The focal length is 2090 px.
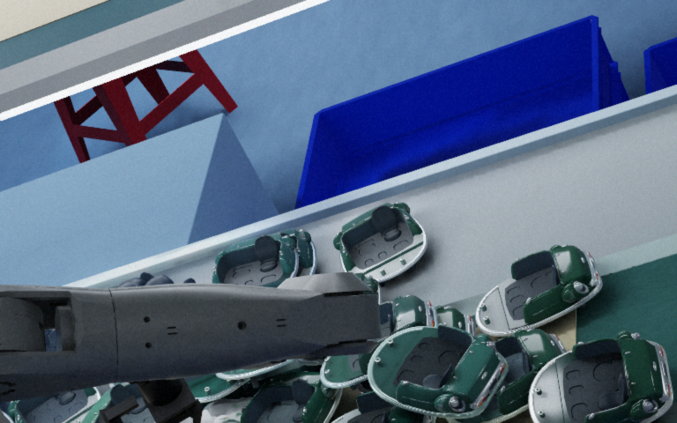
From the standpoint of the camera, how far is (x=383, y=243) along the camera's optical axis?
3.415m

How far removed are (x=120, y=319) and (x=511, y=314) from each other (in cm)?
78.4

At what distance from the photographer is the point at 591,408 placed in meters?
2.786

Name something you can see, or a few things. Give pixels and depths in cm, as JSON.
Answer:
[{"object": "green toy car shell", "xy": [550, 273], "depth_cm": 309.6}]

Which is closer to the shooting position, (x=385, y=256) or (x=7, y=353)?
(x=7, y=353)

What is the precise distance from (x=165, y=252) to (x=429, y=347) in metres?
0.932

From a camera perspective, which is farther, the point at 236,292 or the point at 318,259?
the point at 318,259

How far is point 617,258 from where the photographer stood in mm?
3119

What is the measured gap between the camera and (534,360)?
2.879 m

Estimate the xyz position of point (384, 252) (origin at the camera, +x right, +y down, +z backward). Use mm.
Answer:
(75, 67, -3393)

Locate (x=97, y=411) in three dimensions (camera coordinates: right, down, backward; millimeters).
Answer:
(-378, 313, -3276)

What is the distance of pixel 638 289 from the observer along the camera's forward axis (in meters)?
3.032

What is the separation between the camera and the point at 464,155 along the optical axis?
3575 mm

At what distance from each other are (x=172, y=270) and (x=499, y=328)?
0.875m

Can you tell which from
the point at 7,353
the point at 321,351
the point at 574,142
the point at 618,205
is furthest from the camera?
the point at 574,142

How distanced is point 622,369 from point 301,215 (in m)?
0.981

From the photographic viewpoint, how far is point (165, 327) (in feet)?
8.083

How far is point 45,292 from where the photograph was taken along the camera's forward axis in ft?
8.073
